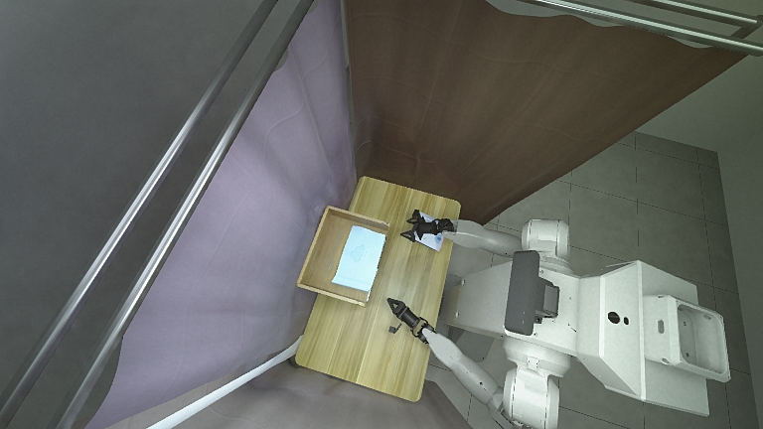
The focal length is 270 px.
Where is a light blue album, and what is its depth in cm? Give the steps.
Location: (357, 245)
Endpoints: (350, 286), (369, 230)
Apparent size = sqrt((369 - 350)^2 + (286 - 230)^2) = 59 px
Real size: about 23.8 cm
Depth = focal length * real size / apparent size = 270 * 23.8 / 59 = 108.9 cm
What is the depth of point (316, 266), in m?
1.071
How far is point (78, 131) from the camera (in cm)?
76.8
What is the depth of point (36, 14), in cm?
62.8
